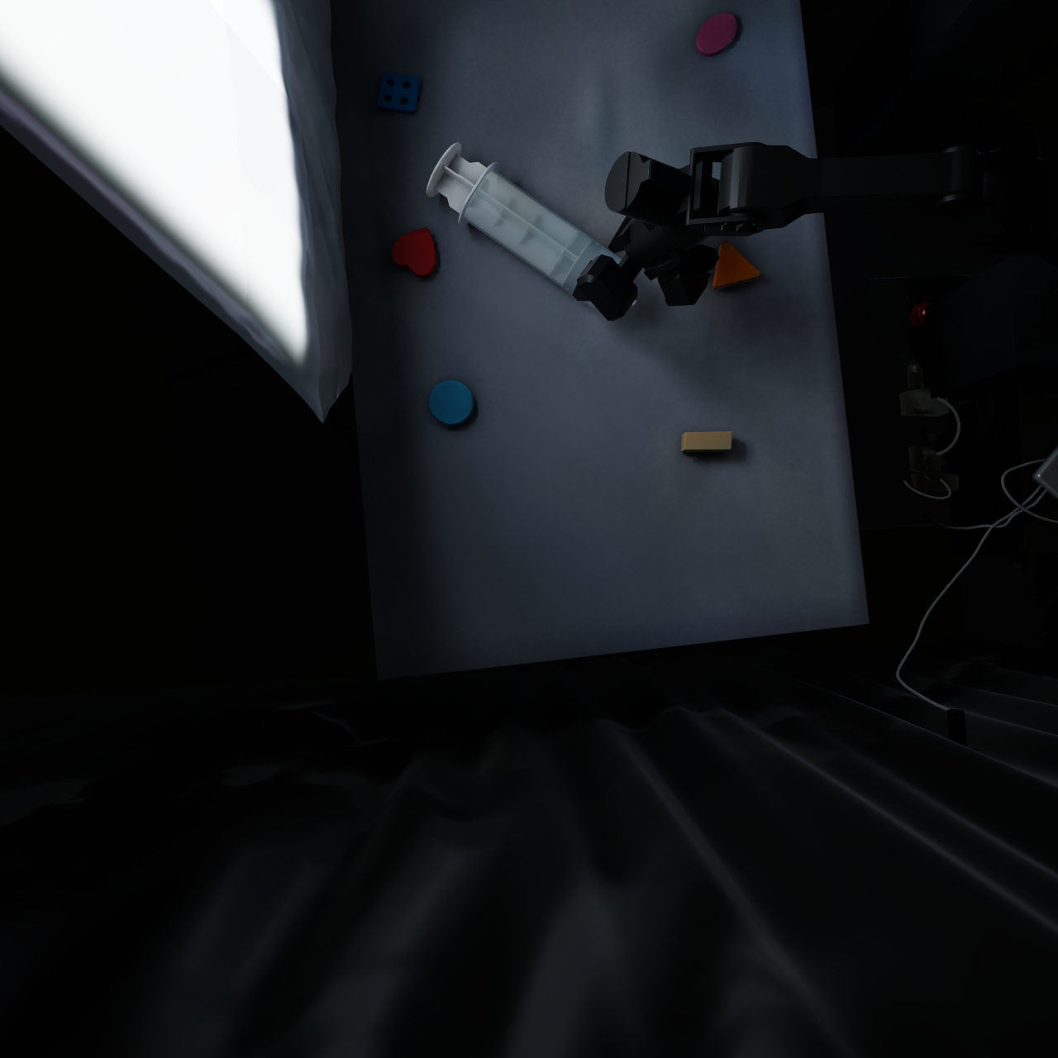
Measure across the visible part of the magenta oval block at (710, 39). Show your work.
Physical size ≈ 6.2 cm
Edge pixels: (698, 52), (733, 17)
Size in pixels = √((733 − 698)² + (52 − 17)²) = 49 px
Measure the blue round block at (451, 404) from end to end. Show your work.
Physical size ≈ 5.6 cm
Edge pixels: (451, 380), (451, 425)
Size in pixels = 425 − 380 = 45 px
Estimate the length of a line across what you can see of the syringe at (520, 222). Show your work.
Physical size ≈ 6.7 cm
Edge pixels: (502, 246), (538, 200)
Size in pixels = √((538 − 502)² + (246 − 200)²) = 58 px
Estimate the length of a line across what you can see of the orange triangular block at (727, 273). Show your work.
Physical size ≈ 5.3 cm
Edge pixels: (713, 288), (743, 256)
Size in pixels = √((743 − 713)² + (288 − 256)²) = 44 px
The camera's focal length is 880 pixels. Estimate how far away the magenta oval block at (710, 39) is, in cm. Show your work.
Depth = focal length × physical size ÷ size in pixels = 880 × 6.2 ÷ 49 = 111.3 cm
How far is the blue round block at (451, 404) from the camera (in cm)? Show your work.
Depth = focal length × physical size ÷ size in pixels = 880 × 5.6 ÷ 45 = 109.5 cm
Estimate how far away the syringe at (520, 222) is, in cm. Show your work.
Depth = focal length × physical size ÷ size in pixels = 880 × 6.7 ÷ 58 = 101.7 cm
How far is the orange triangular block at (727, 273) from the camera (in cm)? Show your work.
Depth = focal length × physical size ÷ size in pixels = 880 × 5.3 ÷ 44 = 106.0 cm
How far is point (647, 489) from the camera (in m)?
1.090
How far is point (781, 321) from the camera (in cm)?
110.3
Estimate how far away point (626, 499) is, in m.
1.089
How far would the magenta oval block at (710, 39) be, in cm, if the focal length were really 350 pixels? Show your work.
Depth = focal length × physical size ÷ size in pixels = 350 × 6.2 ÷ 49 = 44.3 cm
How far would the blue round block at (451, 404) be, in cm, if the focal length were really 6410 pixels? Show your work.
Depth = focal length × physical size ÷ size in pixels = 6410 × 5.6 ÷ 45 = 797.7 cm
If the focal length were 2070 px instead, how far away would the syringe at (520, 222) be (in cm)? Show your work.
Depth = focal length × physical size ÷ size in pixels = 2070 × 6.7 ÷ 58 = 239.1 cm
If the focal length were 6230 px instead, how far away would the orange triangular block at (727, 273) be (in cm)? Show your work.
Depth = focal length × physical size ÷ size in pixels = 6230 × 5.3 ÷ 44 = 750.4 cm
